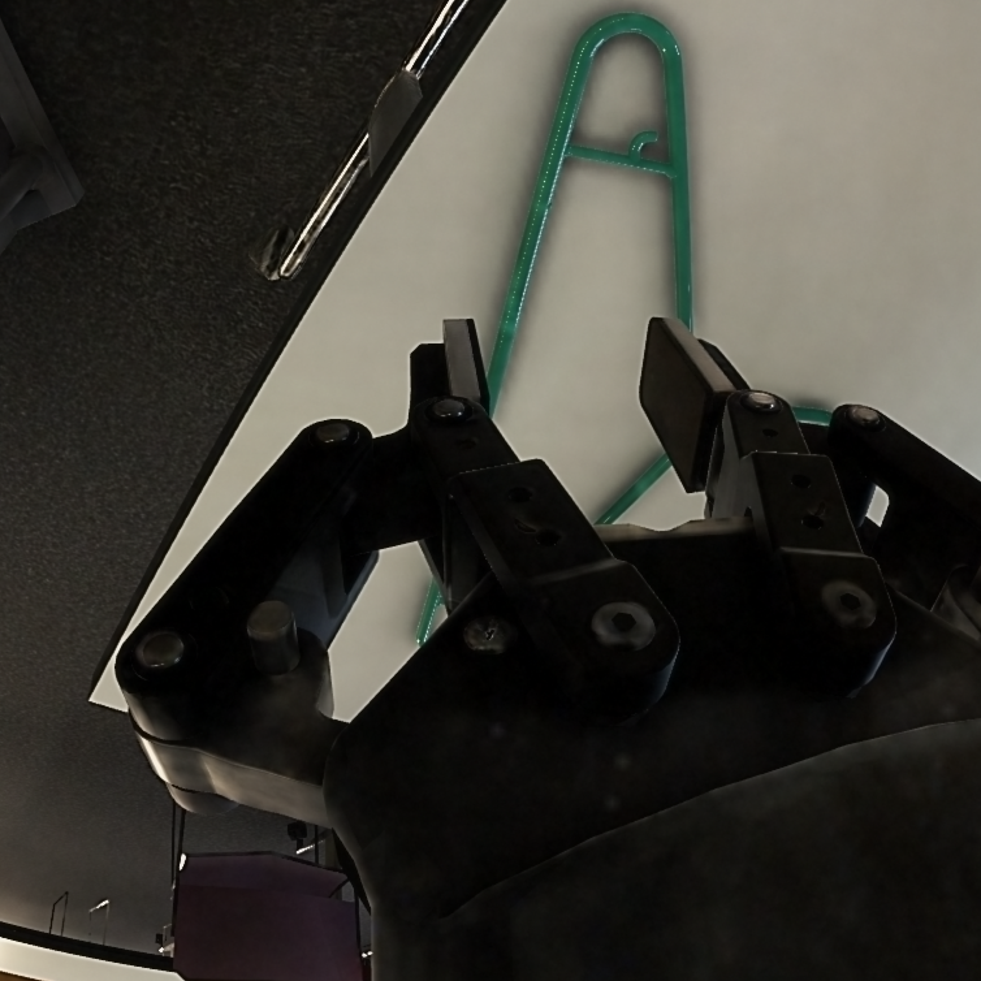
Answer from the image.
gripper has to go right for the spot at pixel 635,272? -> Yes.
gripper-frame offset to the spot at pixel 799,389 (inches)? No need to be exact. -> You'd move 7 inches to the right, 4 inches down and 8 inches forward.
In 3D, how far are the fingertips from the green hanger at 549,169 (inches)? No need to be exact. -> I estimate 6 inches.
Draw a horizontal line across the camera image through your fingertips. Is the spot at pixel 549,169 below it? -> No.
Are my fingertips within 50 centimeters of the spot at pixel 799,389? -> Yes.
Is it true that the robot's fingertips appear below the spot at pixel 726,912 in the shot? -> No.
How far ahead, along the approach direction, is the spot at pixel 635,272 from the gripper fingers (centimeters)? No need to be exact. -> About 18 centimeters along the axis.
